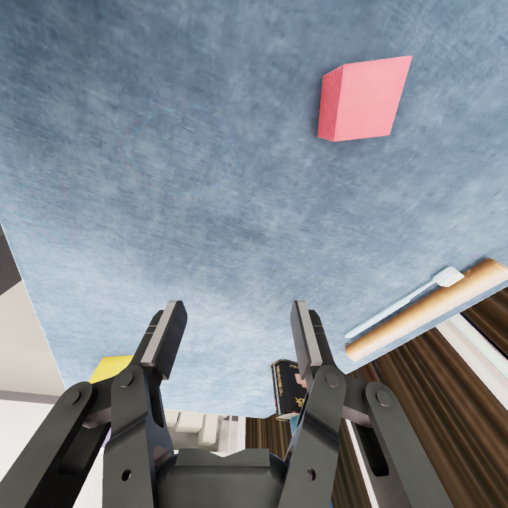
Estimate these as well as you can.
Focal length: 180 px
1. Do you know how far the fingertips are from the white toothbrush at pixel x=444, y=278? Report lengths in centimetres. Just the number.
26.1
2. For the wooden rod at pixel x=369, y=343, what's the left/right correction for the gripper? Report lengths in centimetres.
19.8 right
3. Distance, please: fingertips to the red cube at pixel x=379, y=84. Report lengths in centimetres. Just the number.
15.1
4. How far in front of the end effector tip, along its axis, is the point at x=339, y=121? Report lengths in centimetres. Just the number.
6.1
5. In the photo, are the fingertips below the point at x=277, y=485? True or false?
false
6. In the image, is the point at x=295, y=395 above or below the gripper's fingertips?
below
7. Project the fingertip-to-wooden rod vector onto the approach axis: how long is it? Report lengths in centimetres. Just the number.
7.3
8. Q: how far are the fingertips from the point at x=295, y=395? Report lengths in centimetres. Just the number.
31.0
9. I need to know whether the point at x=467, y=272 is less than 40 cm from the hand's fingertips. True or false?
true
